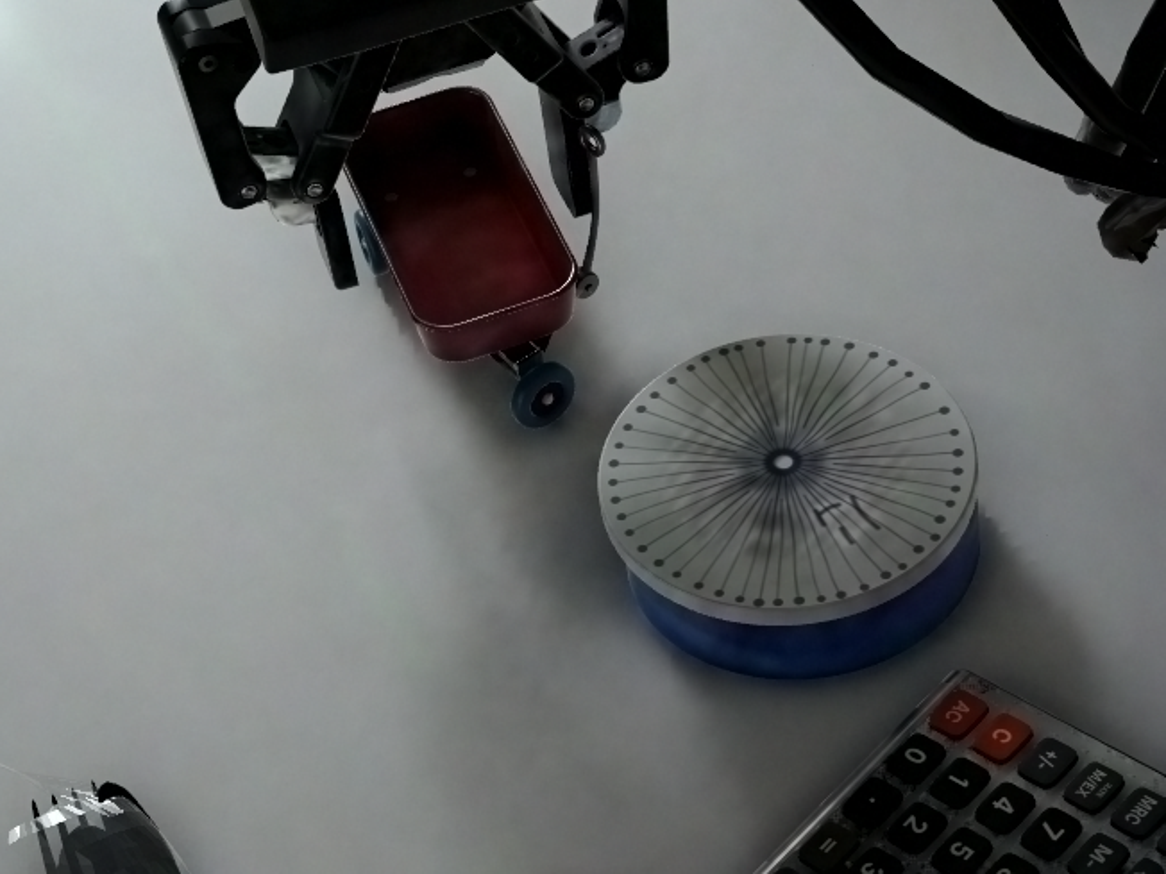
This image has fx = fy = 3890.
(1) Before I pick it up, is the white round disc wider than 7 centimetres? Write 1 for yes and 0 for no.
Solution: 1
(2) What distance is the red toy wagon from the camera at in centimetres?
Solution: 115.0
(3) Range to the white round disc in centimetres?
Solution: 104.1
